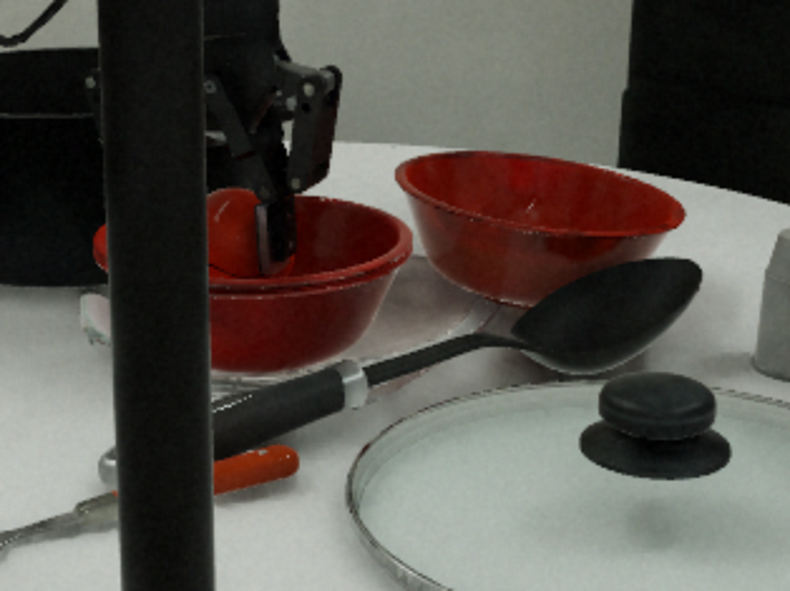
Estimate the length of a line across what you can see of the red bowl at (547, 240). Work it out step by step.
Actual size: about 13.4 cm
Edge pixels: (410, 215), (656, 250)
Size in the image = sqrt((656 - 410)^2 + (250 - 215)^2) = 248 px
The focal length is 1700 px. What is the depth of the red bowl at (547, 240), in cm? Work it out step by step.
Depth = focal length * actual size / size in the image = 1700 * 13.4 / 248 = 91.9 cm
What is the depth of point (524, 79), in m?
2.09
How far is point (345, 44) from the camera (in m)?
2.18
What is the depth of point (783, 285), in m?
0.83
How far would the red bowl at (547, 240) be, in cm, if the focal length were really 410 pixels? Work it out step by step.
Depth = focal length * actual size / size in the image = 410 * 13.4 / 248 = 22.2 cm
